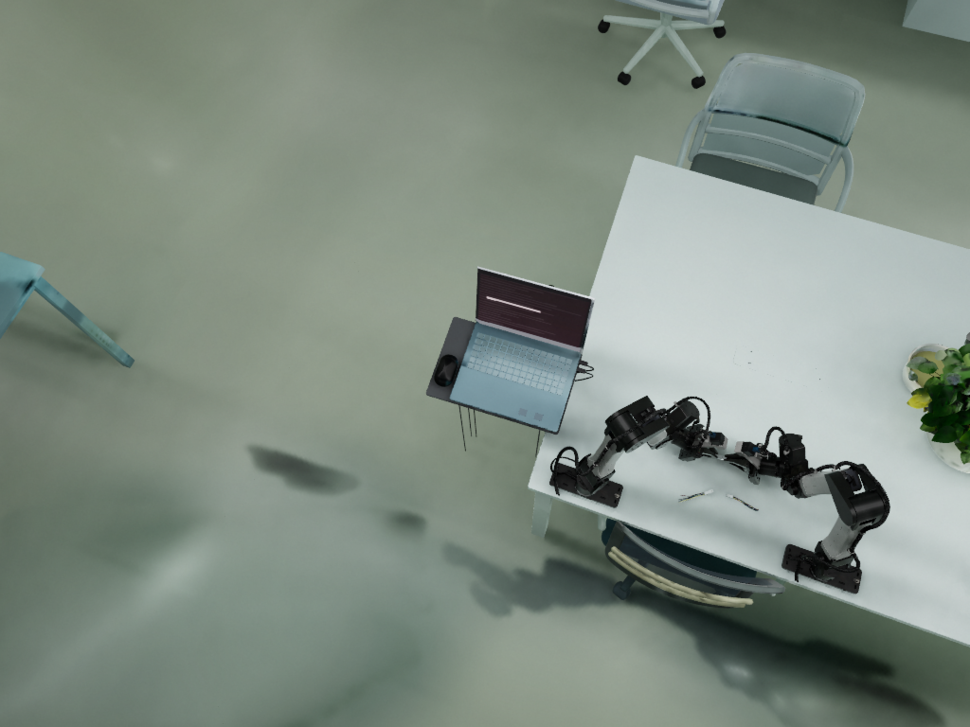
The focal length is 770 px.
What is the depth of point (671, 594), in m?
2.329
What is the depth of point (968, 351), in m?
2.026
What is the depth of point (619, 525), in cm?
206.4
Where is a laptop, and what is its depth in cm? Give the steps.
Position in the image: (524, 376)
Endpoints: (505, 416), (541, 284)
Size in pixels = sqrt((541 - 505)**2 + (416 - 284)**2) = 137 px
Real size ~ 38.5 cm
Distance from the camera = focal length * real size / size in pixels = 770 * 38.5 / 137 = 216.4 cm
